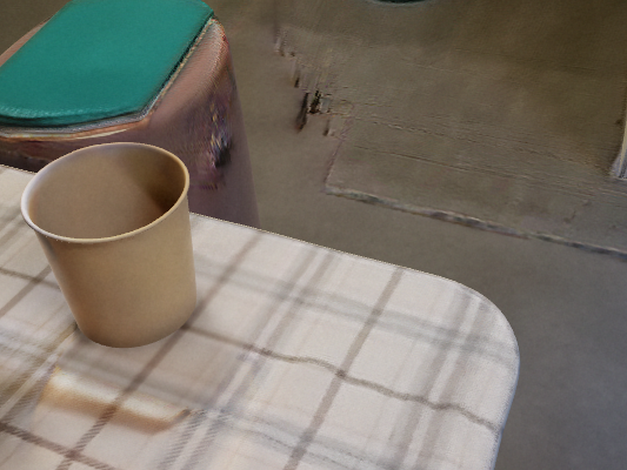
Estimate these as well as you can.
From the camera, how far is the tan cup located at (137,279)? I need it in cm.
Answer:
About 37.3 cm.
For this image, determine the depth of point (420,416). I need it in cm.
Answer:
About 36.8 cm.
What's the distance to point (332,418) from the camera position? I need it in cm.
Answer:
About 36.8 cm.
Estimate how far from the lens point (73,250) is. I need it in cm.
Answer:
About 35.5 cm.
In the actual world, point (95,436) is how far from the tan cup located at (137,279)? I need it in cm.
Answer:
About 8.3 cm.
